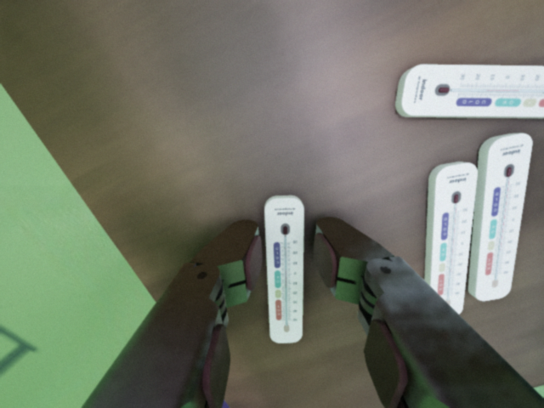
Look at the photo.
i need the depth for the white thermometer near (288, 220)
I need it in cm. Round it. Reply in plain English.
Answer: I'd say 16 centimetres.
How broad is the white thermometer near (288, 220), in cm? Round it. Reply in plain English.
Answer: I'd say 3 centimetres.
